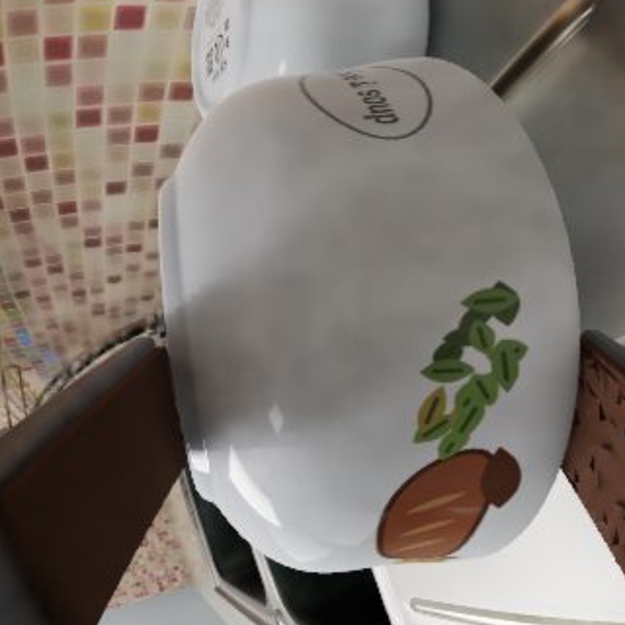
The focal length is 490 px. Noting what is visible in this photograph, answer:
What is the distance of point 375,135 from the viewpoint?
0.258 feet

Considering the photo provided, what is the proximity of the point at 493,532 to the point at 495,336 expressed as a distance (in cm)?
4.4

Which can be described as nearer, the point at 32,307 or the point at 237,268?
the point at 237,268

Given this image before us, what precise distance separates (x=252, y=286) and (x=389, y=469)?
0.035 metres

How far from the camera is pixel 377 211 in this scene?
0.073m

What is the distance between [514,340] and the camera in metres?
0.071

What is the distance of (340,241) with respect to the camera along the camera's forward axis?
7.1 cm

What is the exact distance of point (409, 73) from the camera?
9.3cm

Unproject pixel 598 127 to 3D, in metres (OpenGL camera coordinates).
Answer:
(0.077, 0.052, -0.113)

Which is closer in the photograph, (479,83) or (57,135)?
(479,83)

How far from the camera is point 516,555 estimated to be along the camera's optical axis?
0.162 metres

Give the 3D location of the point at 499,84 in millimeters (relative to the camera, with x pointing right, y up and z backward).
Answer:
(58, 74, -139)

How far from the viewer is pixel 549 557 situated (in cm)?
14.7

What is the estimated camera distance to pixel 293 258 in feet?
0.233

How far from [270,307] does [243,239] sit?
1.2 cm

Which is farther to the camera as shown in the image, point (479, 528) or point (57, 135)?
point (57, 135)

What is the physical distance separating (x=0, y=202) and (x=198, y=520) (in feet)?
2.598

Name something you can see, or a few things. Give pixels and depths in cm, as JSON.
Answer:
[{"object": "white bowl", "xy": [375, 233], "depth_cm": 7.2}]
